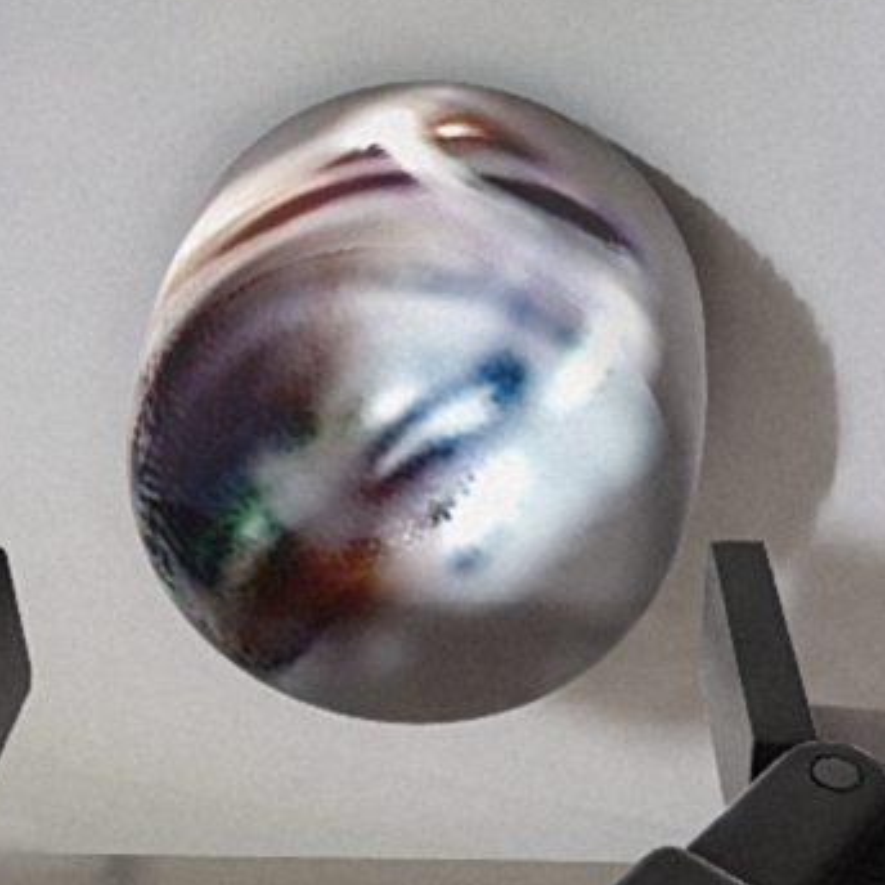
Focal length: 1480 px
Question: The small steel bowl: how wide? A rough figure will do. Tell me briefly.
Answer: The small steel bowl: about 3 inches.

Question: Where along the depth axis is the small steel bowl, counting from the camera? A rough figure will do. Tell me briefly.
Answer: Close to 8 inches.

